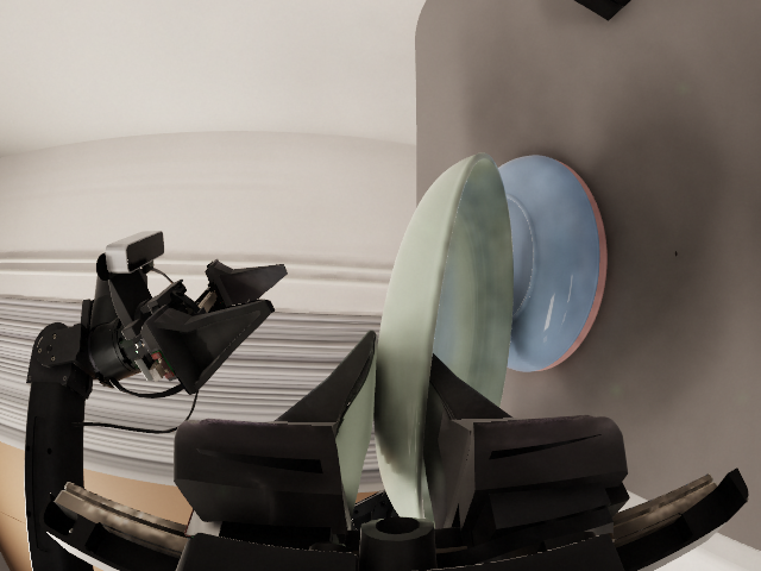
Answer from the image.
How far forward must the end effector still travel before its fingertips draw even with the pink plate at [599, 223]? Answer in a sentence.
It's 98 mm.
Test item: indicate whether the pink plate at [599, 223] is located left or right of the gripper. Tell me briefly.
Right.
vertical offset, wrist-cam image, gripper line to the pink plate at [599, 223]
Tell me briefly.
27 mm up in the wrist view.
